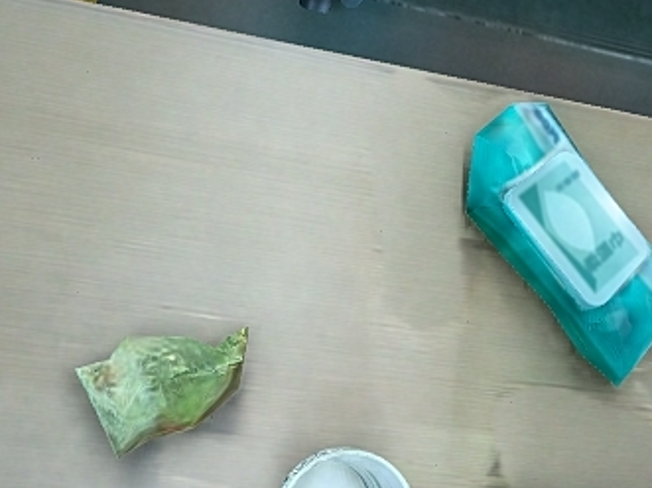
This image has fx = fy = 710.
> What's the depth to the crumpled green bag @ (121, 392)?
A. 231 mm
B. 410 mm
B. 410 mm
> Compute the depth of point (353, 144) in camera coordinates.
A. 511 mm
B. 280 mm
A. 511 mm
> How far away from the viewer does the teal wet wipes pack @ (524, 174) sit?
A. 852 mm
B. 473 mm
B. 473 mm
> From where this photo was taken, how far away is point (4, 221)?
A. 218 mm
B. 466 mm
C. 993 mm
B. 466 mm
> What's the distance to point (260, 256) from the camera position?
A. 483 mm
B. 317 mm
A. 483 mm
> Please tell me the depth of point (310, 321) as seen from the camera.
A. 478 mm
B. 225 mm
A. 478 mm
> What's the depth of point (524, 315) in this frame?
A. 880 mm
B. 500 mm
B. 500 mm
